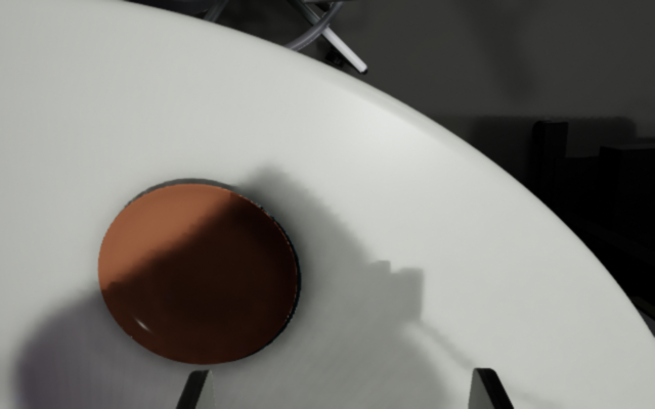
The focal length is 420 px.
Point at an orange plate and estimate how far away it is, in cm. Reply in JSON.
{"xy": [231, 267], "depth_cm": 21.7}
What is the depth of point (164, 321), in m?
0.223
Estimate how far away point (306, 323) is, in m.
0.234
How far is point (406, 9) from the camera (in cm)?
118.2
